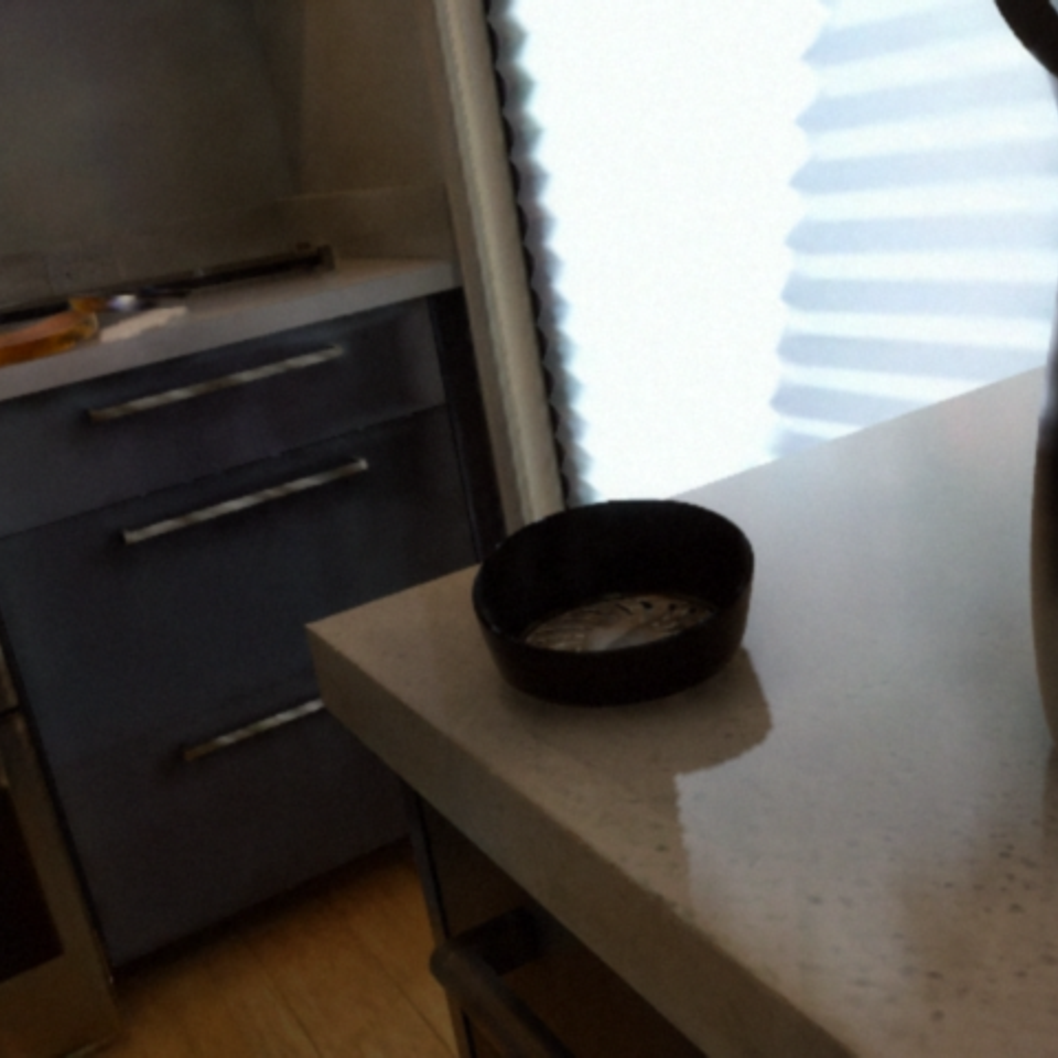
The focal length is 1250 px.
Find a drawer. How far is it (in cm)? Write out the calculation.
Pixel: (47, 461)
Endpoints: (180, 355), (214, 473)
Apparent span = sqrt((214 - 180)^2 + (473 - 355)^2) = 123 px
Physical span ≈ 15.7 cm
Depth = focal length * physical span / apparent span = 1250 * 15.7 / 123 = 159.6 cm
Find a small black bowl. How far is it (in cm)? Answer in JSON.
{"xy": [609, 554], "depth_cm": 43.7}
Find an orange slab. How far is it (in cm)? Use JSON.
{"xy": [80, 327], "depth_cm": 154.9}
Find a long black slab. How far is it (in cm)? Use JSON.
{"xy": [256, 265], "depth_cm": 186.7}
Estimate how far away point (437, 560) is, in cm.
179.0
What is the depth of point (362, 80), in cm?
184.5
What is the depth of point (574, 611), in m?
0.431
